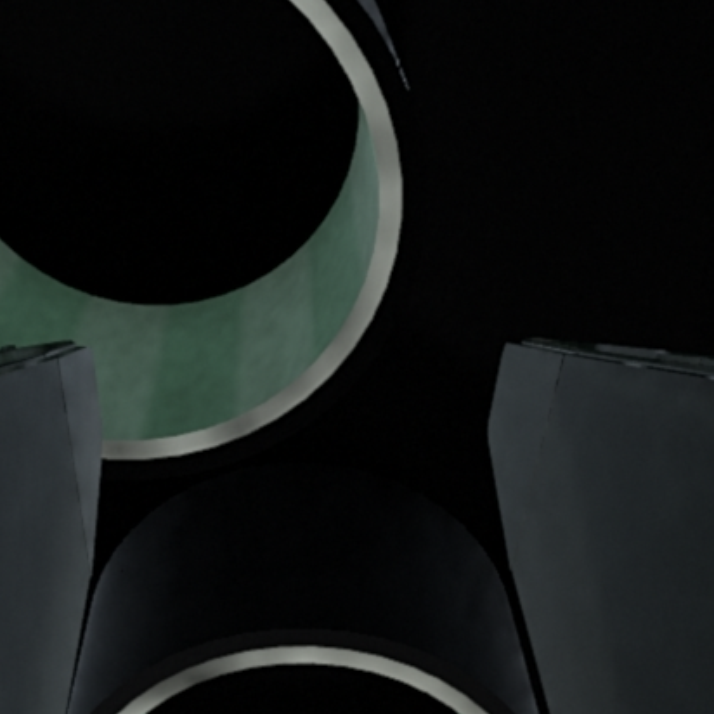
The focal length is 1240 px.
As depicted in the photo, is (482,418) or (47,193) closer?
(47,193)

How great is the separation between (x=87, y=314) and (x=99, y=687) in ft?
0.204

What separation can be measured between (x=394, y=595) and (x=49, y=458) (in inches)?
5.23

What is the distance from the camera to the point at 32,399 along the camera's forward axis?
7.7 centimetres

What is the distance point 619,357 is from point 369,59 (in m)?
0.089

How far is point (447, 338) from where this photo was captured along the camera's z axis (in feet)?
0.755

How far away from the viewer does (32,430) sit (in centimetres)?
7.7

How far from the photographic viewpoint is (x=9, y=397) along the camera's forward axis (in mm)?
71

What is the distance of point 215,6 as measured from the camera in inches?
7.93

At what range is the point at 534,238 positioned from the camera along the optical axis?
0.223 m

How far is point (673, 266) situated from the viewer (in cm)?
22.6

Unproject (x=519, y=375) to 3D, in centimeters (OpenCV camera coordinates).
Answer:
(1.3, 0.1, 10.1)

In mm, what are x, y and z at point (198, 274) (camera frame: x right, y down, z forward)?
(-29, -15, 222)

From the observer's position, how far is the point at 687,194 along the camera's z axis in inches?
8.68

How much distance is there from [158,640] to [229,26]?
0.102 metres
